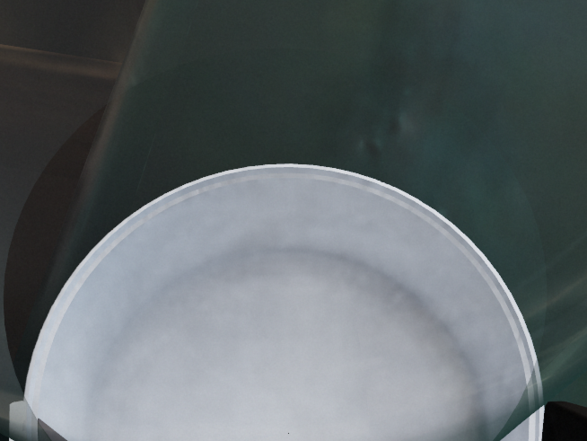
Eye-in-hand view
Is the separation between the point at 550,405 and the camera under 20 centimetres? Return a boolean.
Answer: true
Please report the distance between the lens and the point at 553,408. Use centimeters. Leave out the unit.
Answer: 10.0
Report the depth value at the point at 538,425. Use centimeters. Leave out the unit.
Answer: 23.8
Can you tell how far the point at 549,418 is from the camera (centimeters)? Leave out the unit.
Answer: 10.2
